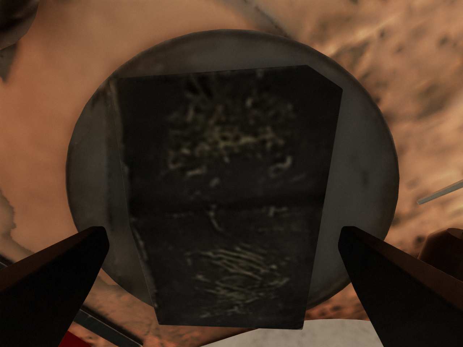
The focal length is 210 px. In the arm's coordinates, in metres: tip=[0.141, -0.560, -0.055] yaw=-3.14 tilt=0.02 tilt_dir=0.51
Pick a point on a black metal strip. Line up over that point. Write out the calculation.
Black metal strip: at (84, 316)
Going straight down, the gripper lands at: (224, 223)
Offset right in the picture ~ -0.083 m
Offset up in the picture ~ -0.072 m
Picture right, in the arm's axes = (cos(yaw), sin(yaw)) = (cos(-3.14), sin(-3.14)) = (-1.000, -0.002)
Picture up, in the arm's axes = (-sin(yaw), cos(yaw)) = (0.002, -1.000)
Move = offset right * picture right + offset up * picture up = -0.083 * (-1.000, -0.002) + (-0.072) * (0.002, -1.000) = (0.083, 0.072) m
Target = tip + move = (0.141, -0.560) + (0.083, 0.072) = (0.224, -0.488) m
Length of the move = sqrt(0.083**2 + 0.072**2) = 0.110 m
Already lined up (within 0.02 m)? 0.110 >= 0.02, so no
